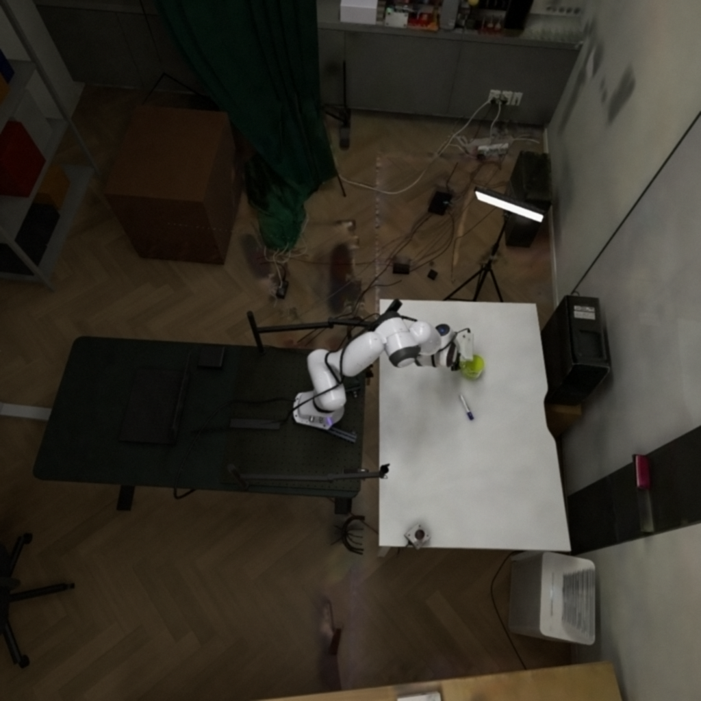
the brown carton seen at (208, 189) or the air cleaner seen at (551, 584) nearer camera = the air cleaner
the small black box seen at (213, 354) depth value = 2.5 metres
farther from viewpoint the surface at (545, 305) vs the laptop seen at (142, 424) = the surface at (545, 305)
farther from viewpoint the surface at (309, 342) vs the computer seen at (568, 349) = the surface at (309, 342)
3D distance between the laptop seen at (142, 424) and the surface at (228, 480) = 0.5 metres
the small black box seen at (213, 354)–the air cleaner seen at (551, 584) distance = 1.8 metres
